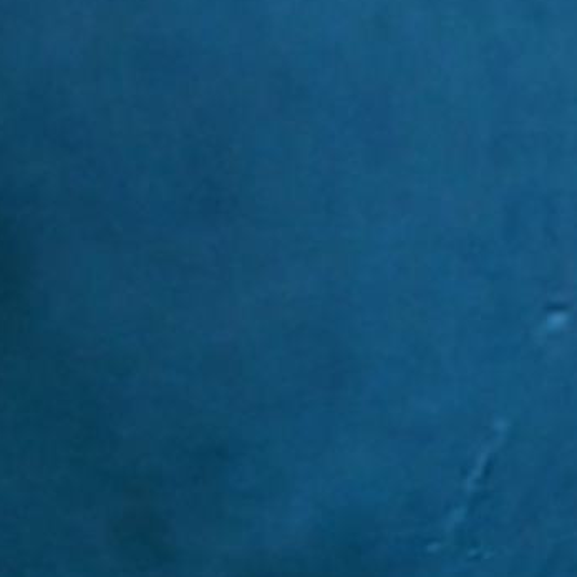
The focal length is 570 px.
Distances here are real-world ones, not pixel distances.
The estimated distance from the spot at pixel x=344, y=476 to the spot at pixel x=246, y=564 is 1.3 in.
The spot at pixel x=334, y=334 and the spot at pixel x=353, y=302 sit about 0.3 in from each other.
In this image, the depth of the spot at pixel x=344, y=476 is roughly 5.0 in.
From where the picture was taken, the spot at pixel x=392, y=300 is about 4.6 in away.
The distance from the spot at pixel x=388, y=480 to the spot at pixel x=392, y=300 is 1.7 in.
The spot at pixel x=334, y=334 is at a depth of 4.6 in.
